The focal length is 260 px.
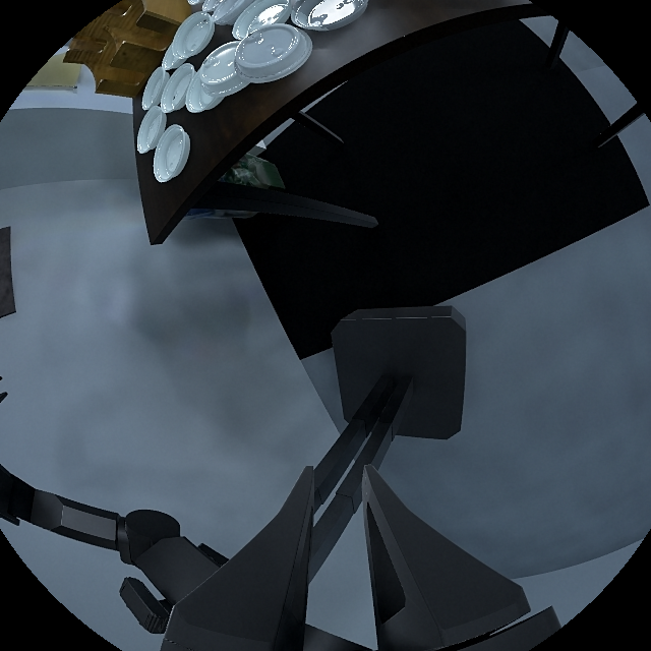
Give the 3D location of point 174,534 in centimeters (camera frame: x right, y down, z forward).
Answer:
(-29.4, 40.7, 34.1)

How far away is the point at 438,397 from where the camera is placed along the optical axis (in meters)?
1.060

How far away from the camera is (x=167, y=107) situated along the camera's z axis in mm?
269

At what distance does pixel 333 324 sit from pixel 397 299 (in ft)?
1.311

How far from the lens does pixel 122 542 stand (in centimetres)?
27.4

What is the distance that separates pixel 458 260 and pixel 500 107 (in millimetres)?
822

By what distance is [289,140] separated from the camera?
1.278 m

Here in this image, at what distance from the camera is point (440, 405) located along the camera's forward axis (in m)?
1.064

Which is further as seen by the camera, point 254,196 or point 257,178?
point 257,178

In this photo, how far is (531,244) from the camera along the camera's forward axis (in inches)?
34.83

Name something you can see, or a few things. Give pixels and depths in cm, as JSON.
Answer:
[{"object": "white cup lid", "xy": [174, 163], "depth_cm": 29.7}]

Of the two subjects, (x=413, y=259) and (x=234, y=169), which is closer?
(x=413, y=259)

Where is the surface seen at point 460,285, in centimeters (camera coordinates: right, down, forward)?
(62.2, -18.6, 110.4)

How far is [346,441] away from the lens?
0.752m

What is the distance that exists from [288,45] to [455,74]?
4.272 ft

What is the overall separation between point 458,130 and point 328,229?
33.44 inches

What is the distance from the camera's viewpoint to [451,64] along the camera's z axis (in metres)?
0.740

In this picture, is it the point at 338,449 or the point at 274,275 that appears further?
the point at 274,275
